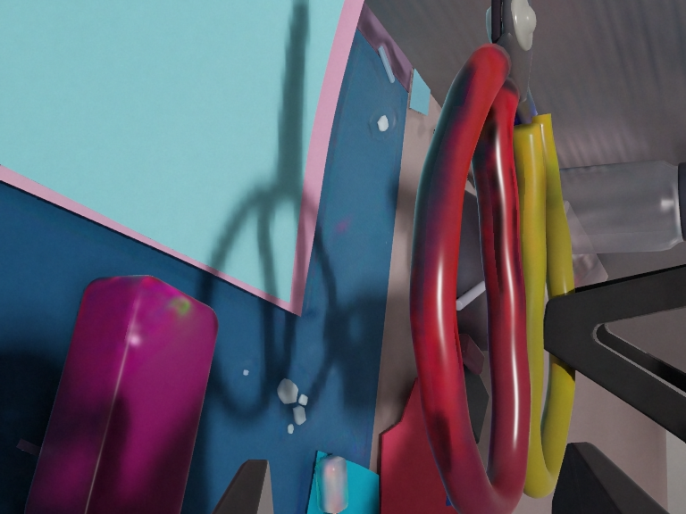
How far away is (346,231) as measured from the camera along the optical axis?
414mm

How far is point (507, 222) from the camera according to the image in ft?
0.502

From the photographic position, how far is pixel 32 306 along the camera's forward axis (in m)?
0.228

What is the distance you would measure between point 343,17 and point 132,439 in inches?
10.77

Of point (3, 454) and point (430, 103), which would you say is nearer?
point (3, 454)

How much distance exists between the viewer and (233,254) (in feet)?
1.017

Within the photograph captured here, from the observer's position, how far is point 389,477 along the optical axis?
43.5 centimetres

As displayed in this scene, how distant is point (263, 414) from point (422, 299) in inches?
9.16

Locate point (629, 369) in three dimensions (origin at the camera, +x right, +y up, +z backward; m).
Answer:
(0.076, -0.030, -0.183)

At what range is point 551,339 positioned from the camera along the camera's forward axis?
0.198 m

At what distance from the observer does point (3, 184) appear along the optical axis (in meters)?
0.221

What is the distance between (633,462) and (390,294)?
1142 mm

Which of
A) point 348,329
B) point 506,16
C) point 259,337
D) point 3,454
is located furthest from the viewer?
point 348,329

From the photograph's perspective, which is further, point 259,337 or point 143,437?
point 259,337

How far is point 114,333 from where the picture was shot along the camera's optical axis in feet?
0.744

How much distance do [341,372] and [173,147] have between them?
0.177m

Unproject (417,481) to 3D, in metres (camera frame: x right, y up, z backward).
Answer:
(0.051, -0.154, -0.471)
